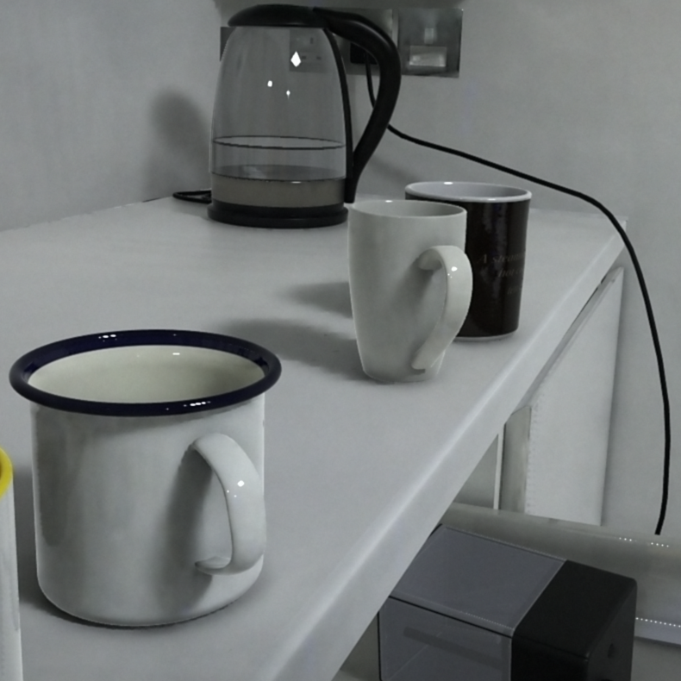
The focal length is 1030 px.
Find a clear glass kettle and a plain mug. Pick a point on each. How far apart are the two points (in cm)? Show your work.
Clear glass kettle: pixel (261, 104), depth ≈ 110.5 cm
Plain mug: pixel (408, 307), depth ≈ 59.4 cm
Gap in the image plane ≈ 27.6 cm
Depth gap = 110.5 - 59.4 = 51.1 cm
Distance = √(gap in the image plane² + depth gap²) = √(27.6² + 51.1²) = 58.1 cm
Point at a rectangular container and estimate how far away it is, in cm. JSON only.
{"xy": [493, 589], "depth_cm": 63.1}
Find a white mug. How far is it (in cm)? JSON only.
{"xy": [115, 502], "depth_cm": 33.0}
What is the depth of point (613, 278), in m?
1.26
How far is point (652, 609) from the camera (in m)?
0.73
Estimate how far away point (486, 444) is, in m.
0.61
